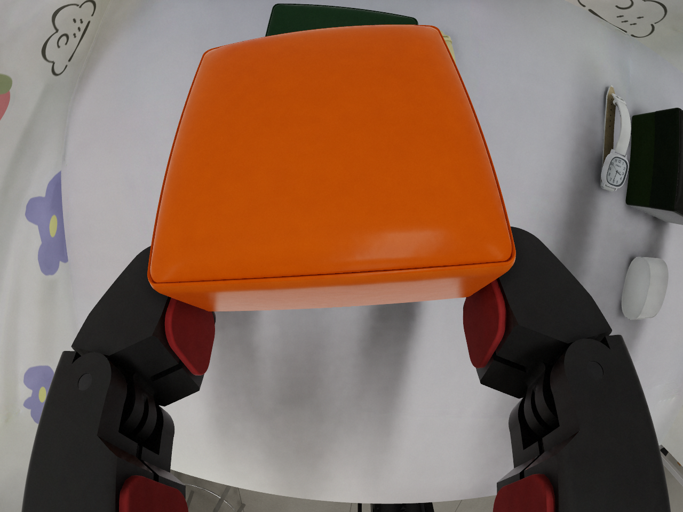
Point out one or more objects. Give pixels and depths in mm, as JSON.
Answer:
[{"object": "white wristwatch", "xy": [616, 162], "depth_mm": 222}]

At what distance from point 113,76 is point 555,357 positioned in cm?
41.9

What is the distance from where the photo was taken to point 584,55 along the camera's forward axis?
0.724 ft

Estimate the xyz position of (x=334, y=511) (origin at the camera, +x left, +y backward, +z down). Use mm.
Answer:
(39, -1326, 1368)

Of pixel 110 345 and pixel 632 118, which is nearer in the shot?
pixel 110 345

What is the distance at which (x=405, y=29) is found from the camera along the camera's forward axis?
0.316 ft

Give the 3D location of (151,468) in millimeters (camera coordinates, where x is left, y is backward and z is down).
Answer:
(57, -68, 63)

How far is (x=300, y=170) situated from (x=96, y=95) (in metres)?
0.35

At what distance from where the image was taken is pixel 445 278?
2.98 inches

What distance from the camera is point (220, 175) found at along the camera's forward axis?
0.259 feet

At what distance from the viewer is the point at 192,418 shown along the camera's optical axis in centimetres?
32.6

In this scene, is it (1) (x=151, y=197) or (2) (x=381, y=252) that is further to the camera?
(1) (x=151, y=197)

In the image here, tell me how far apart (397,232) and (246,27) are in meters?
0.28

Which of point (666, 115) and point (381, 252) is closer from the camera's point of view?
point (381, 252)

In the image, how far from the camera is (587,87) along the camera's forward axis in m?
0.23

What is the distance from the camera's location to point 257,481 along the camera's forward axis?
34.5cm

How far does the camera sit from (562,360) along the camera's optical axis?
2.68 inches

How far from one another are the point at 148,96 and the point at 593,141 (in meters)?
0.45
